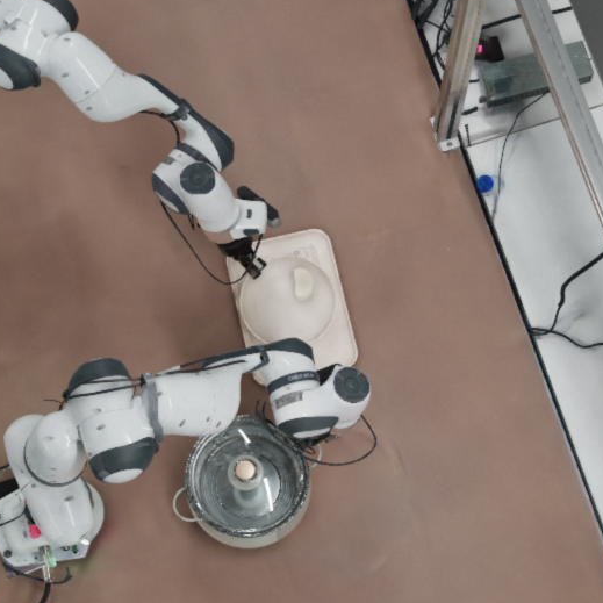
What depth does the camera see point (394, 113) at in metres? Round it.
4.6
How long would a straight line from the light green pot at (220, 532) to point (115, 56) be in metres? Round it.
1.1
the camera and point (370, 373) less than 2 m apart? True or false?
False.
